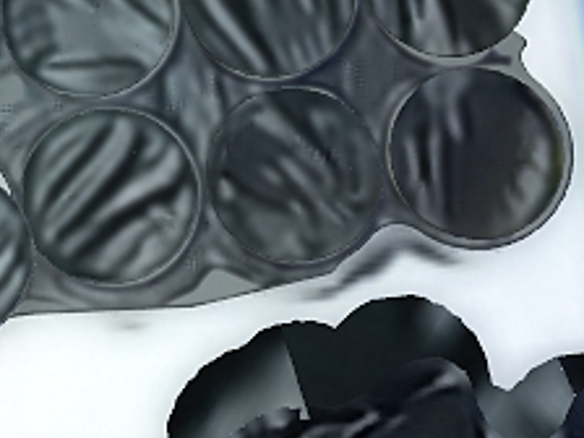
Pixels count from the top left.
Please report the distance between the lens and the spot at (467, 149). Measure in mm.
302
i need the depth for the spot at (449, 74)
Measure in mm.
305
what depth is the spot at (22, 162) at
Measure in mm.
290
